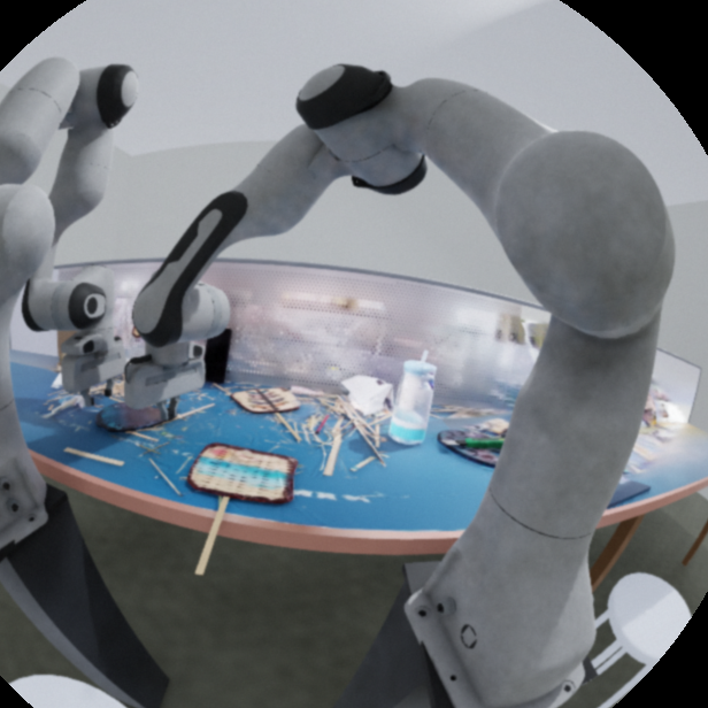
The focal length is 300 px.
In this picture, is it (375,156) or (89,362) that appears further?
(89,362)

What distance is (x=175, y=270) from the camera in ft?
1.152

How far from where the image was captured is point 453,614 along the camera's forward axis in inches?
7.30

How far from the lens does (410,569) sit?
0.886 ft

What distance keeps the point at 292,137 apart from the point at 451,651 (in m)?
0.613

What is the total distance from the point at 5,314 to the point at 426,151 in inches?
18.93

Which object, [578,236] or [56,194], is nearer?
[578,236]

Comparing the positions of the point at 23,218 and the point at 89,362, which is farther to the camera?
the point at 89,362

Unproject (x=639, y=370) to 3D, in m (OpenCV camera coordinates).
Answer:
(0.218, 0.007, 0.160)

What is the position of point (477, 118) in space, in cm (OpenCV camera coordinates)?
(10.9, -19.9, 19.1)

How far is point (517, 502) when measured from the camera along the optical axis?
0.179m

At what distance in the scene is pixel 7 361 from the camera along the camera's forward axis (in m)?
0.181

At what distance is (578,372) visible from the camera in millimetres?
189

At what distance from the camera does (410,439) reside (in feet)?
1.978

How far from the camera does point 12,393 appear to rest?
0.622 ft

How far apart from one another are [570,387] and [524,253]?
11.3 centimetres

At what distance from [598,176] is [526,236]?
46 mm

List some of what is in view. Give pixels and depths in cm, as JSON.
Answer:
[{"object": "blue striped woven panel", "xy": [249, 472], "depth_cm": 41.5}, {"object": "leaf pattern woven panel", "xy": [283, 397], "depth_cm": 77.9}, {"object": "crumpled white paper", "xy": [376, 394], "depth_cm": 80.0}]
